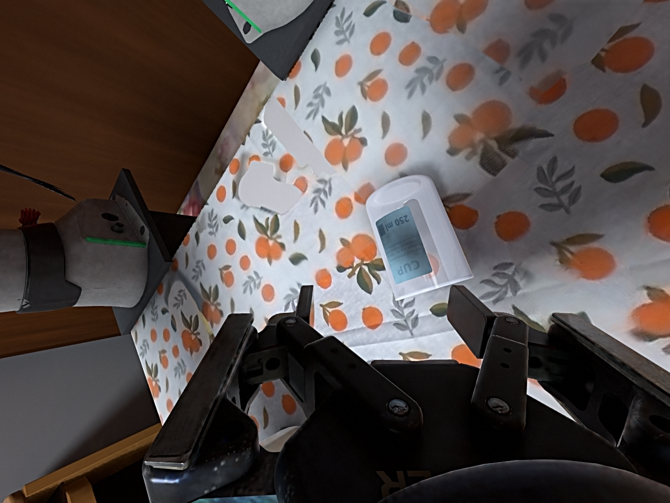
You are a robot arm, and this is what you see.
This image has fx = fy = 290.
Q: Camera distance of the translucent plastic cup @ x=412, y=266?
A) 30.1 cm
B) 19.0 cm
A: B
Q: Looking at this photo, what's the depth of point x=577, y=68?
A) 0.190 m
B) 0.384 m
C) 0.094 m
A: A
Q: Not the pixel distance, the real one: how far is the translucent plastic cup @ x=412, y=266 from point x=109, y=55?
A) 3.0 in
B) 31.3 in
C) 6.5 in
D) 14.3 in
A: B
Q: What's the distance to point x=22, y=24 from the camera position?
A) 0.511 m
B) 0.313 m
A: A
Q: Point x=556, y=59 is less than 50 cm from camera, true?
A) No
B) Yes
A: B
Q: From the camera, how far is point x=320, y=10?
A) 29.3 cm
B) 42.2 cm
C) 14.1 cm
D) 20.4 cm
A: A
